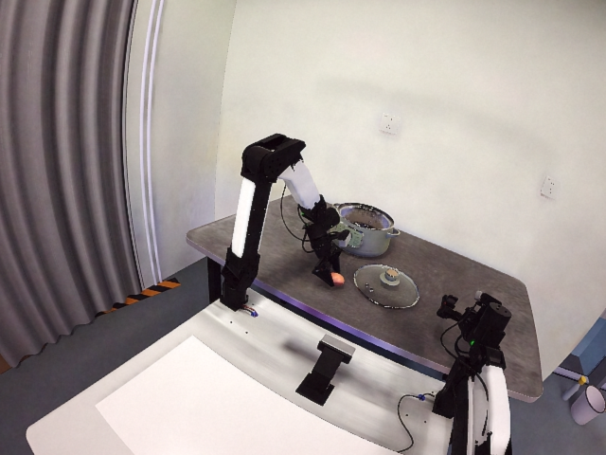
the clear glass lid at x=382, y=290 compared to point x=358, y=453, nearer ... point x=358, y=453
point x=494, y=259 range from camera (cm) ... 111.4
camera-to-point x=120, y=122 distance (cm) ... 108.1
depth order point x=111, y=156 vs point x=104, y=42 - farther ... point x=111, y=156
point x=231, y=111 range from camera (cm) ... 162.8
